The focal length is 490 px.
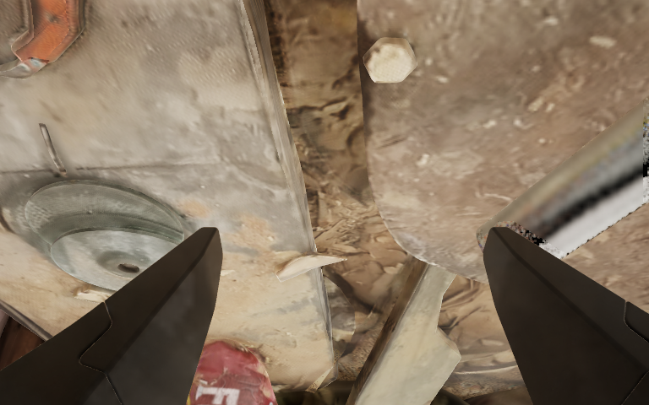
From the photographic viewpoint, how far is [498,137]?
22.0cm

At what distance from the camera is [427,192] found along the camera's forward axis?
0.270 meters

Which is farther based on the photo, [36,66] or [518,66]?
[36,66]

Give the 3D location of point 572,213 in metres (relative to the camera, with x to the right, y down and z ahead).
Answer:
(0.075, 0.003, 0.148)

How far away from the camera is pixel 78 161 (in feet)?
1.194

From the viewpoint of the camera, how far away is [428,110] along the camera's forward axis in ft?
0.706

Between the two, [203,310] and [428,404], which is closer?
[203,310]

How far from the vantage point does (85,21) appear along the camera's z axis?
0.878ft

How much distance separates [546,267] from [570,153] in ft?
0.459

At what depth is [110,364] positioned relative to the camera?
0.070m

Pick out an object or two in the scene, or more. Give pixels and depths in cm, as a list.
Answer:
- nail [61,167]: 36.4 cm
- small pale wood chip [384,56]: 18.7 cm
- orange handled curved knife [40,35]: 26.3 cm
- wood shaving [310,260]: 45.9 cm
- grey-green metal wheel [122,208]: 39.9 cm

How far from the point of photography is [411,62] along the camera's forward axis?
18.3 centimetres

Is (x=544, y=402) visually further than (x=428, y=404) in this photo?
No

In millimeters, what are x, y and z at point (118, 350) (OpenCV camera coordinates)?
(-31, 22, 73)

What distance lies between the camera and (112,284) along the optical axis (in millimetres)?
497

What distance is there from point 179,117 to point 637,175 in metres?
0.267

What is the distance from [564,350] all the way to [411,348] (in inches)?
22.84

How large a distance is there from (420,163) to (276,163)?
0.452 feet
